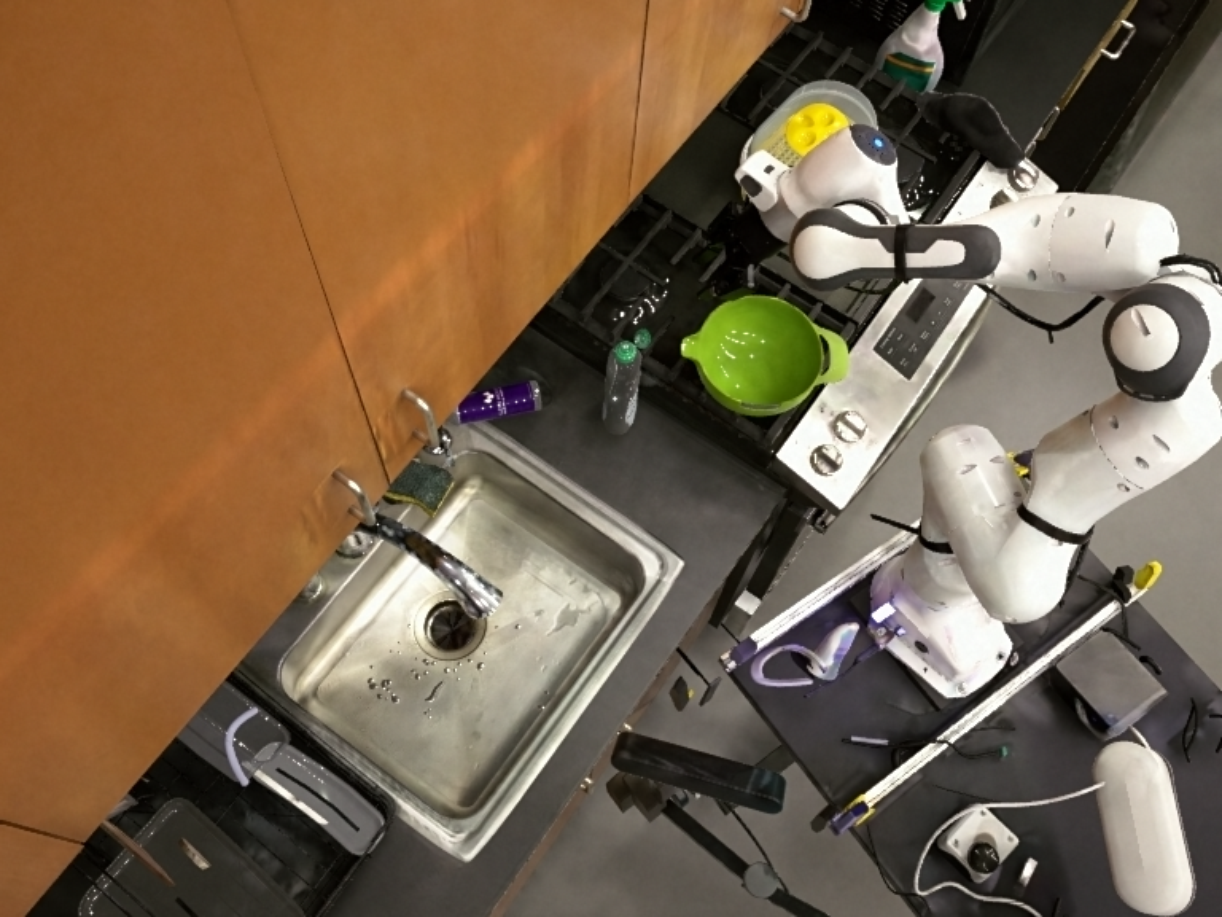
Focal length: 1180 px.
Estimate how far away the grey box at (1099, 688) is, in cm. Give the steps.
Physical size ≈ 11.6 cm
Endpoints: (1074, 712), (1134, 657)
Size in the image = sqrt((1134 - 1074)^2 + (712 - 657)^2) = 81 px
Depth = focal length * physical size / size in the image = 1180 * 11.6 / 81 = 169.0 cm
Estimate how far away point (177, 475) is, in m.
0.89
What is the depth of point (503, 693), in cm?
184.1
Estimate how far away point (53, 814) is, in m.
1.03
